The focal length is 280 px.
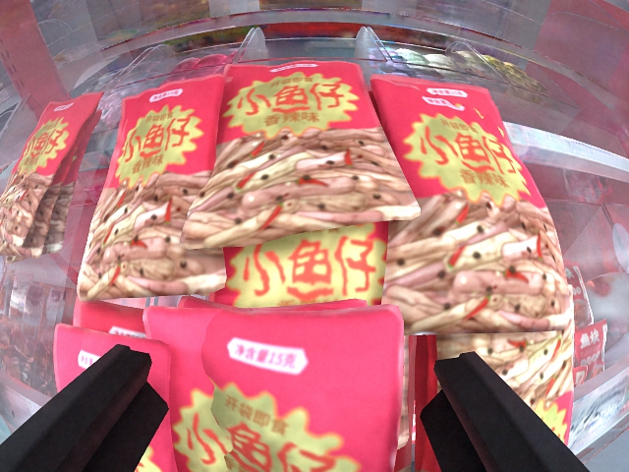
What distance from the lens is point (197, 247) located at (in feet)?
0.260

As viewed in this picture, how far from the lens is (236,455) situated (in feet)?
0.216

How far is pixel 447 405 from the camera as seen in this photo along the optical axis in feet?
0.188

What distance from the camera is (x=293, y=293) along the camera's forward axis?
3.61 inches

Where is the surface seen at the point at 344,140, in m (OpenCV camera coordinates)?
(0.011, -0.036, 0.100)

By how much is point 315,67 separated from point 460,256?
0.123m

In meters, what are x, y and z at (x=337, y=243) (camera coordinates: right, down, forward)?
(0.008, 0.003, 0.096)

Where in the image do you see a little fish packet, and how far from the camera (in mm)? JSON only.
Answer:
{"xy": [296, 129], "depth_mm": 103}

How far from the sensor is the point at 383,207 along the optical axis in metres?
0.080

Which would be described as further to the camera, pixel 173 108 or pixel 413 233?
pixel 173 108

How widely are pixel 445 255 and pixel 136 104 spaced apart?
179 millimetres

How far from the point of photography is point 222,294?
0.308 feet

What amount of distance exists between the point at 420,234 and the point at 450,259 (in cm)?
1.4

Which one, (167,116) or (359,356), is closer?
(359,356)

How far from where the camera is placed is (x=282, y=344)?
0.226ft

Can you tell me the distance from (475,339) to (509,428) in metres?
0.047

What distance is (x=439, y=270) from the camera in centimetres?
8.2

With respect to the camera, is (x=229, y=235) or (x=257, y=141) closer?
(x=229, y=235)
